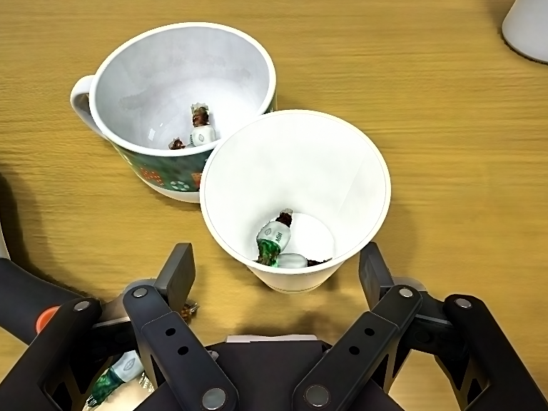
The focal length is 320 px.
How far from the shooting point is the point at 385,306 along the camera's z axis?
111 millimetres

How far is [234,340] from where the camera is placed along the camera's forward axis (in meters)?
0.10

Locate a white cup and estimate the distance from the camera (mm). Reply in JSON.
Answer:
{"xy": [332, 218], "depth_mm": 231}

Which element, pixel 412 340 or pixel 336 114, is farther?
pixel 336 114

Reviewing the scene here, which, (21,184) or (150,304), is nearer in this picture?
(150,304)

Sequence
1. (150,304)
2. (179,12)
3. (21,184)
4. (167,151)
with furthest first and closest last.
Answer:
(179,12), (21,184), (167,151), (150,304)

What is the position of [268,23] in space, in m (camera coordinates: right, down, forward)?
(-0.005, -0.210, 0.374)

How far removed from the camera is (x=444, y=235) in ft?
0.81

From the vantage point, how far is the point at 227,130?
294 millimetres

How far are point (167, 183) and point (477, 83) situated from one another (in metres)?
0.31

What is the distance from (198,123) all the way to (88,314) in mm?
201

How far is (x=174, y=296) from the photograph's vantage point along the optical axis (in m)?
0.14

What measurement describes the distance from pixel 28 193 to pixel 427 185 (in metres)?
0.34

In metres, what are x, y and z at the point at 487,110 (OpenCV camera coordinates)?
(0.206, -0.091, 0.302)

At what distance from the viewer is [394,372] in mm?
113

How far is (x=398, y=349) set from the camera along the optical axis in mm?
122

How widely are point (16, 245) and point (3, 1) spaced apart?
348 millimetres

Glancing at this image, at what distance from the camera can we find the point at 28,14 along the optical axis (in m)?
0.40
